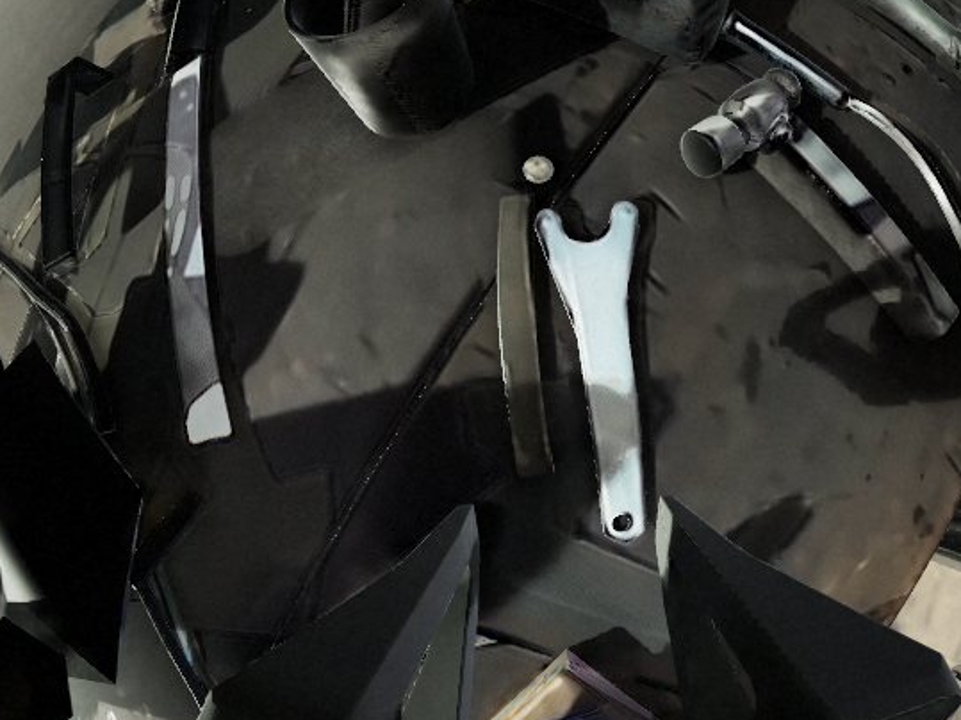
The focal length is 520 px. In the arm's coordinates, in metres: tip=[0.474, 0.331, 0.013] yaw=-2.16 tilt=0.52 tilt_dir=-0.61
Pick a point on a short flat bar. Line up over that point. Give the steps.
Short flat bar: at (521, 407)
Where the gripper would land: (560, 472)
Error right in the image ~ -0.014 m
Error up in the image ~ 0.027 m
Image right, in the arm's axes = (cos(yaw), sin(yaw)) = (cos(-2.16), sin(-2.16)) = (-0.556, -0.831)
Image up, in the arm's axes = (-sin(yaw), cos(yaw)) = (0.831, -0.556)
Move = error right * image right + error up * image up = -0.014 * (-0.556, -0.831) + 0.027 * (0.831, -0.556) = (0.030, -0.003) m
Target = tip + move = (0.474, 0.331) + (0.030, -0.003) = (0.504, 0.328) m
Distance to move = sqrt(0.030**2 + (-0.003)**2) = 0.030 m
Lined up before moving (within 0.02 m)? 0.030 >= 0.02, so no
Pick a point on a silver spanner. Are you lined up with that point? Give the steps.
Silver spanner: at (587, 305)
Where the gripper would land: (560, 472)
Error right in the image ~ 0.014 m
Error up in the image ~ 0.066 m
Image right, in the arm's axes = (cos(yaw), sin(yaw)) = (cos(-2.16), sin(-2.16)) = (-0.556, -0.831)
Image up, in the arm's axes = (-sin(yaw), cos(yaw)) = (0.831, -0.556)
Move = error right * image right + error up * image up = 0.014 * (-0.556, -0.831) + 0.066 * (0.831, -0.556) = (0.047, -0.048) m
Target = tip + move = (0.474, 0.331) + (0.047, -0.048) = (0.521, 0.283) m
Distance to move = sqrt(0.047**2 + (-0.048)**2) = 0.067 m
Lined up (within 0.02 m)? 0.067 >= 0.02, so no
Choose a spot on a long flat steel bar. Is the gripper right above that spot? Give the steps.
Long flat steel bar: at (195, 351)
Where the gripper would land: (560, 472)
Error right in the image ~ -0.169 m
Error up in the image ~ 0.059 m
Image right, in the arm's axes = (cos(yaw), sin(yaw)) = (cos(-2.16), sin(-2.16)) = (-0.556, -0.831)
Image up, in the arm's axes = (-sin(yaw), cos(yaw)) = (0.831, -0.556)
Move = error right * image right + error up * image up = -0.169 * (-0.556, -0.831) + 0.059 * (0.831, -0.556) = (0.143, 0.108) m
Target = tip + move = (0.474, 0.331) + (0.143, 0.108) = (0.617, 0.439) m
Distance to move = sqrt(0.143**2 + 0.108**2) = 0.179 m
Lined up (within 0.02 m)? 0.179 >= 0.02, so no
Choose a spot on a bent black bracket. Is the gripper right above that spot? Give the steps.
Bent black bracket: at (61, 211)
Where the gripper would land: (560, 472)
Error right in the image ~ -0.278 m
Error up in the image ~ 0.148 m
Image right, in the arm's axes = (cos(yaw), sin(yaw)) = (cos(-2.16), sin(-2.16)) = (-0.556, -0.831)
Image up, in the arm's axes = (-sin(yaw), cos(yaw)) = (0.831, -0.556)
Move = error right * image right + error up * image up = -0.278 * (-0.556, -0.831) + 0.148 * (0.831, -0.556) = (0.278, 0.149) m
Target = tip + move = (0.474, 0.331) + (0.278, 0.149) = (0.752, 0.480) m
Distance to move = sqrt(0.278**2 + 0.149**2) = 0.315 m
Lined up (within 0.02 m)? 0.315 >= 0.02, so no
